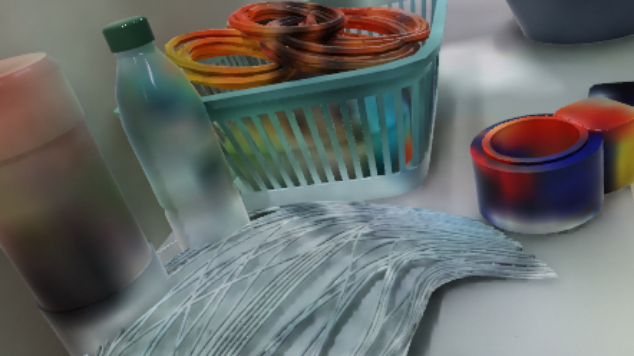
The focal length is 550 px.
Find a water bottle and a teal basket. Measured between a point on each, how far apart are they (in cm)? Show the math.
Water bottle: at (165, 155), depth ~ 40.5 cm
Teal basket: at (280, 96), depth ~ 43.0 cm
Offset in the image plane ~ 9.4 cm
Depth offset = 43.0 - 40.5 = 2.5 cm
Distance = sqrt(offset in the image plane**2 + depth offset**2) = sqrt(9.4**2 + 2.5**2) = 9.7 cm
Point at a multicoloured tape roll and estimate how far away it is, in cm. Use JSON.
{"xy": [610, 155], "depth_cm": 42.6}
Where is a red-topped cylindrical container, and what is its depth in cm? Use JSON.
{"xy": [16, 188], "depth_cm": 30.9}
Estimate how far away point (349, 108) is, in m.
0.52
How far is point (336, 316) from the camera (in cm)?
30.5
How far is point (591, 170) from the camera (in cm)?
39.8
